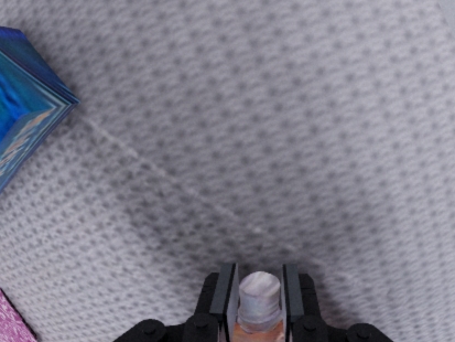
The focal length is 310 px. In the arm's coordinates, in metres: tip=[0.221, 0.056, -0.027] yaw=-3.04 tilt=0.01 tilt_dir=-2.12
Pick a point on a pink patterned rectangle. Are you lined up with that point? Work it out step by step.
Pink patterned rectangle: at (4, 314)
Where the gripper would land: (259, 282)
Error right in the picture: about -0.228 m
Error up in the picture: about -0.091 m
Picture right, in the arm's axes = (cos(yaw), sin(yaw)) = (cos(-3.04), sin(-3.04)) = (-0.995, -0.101)
Picture up, in the arm's axes = (-sin(yaw), cos(yaw)) = (0.101, -0.995)
Move = error right * picture right + error up * picture up = -0.228 * (-0.995, -0.101) + (-0.091) * (0.101, -0.995) = (0.218, 0.114) m
Goal = tip + move = (0.221, 0.056) + (0.218, 0.114) = (0.439, 0.170) m
Distance to move = sqrt(0.218^2 + 0.114^2) = 0.246 m
Lined up (within 0.02 m)? 0.246 >= 0.02, so no
